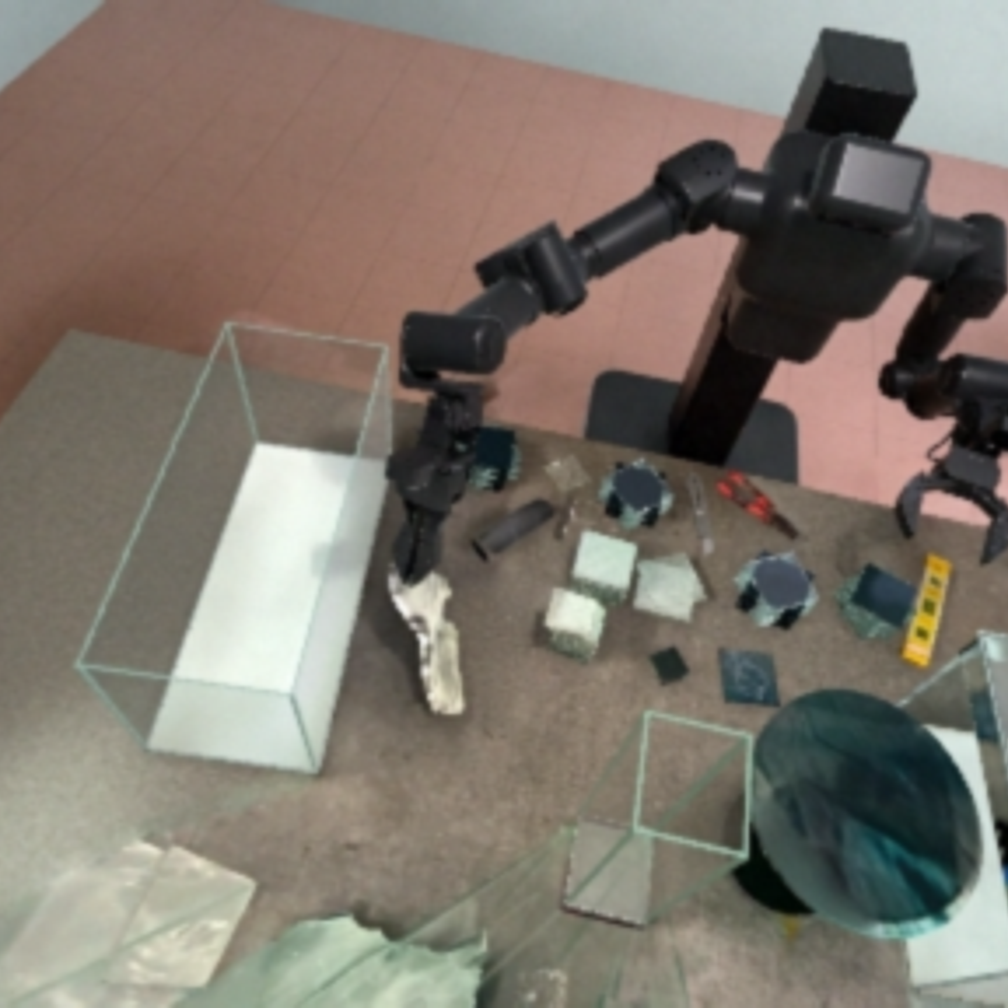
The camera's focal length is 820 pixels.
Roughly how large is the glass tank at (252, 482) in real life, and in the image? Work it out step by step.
Actual size ≈ 64.0 cm
Edge pixels: (188, 755), (288, 333)
Size in pixels = sqrt((288 - 188)^2 + (755 - 333)^2) = 434 px
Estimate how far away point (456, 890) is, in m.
1.117
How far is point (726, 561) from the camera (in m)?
1.458
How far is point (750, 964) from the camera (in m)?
1.099
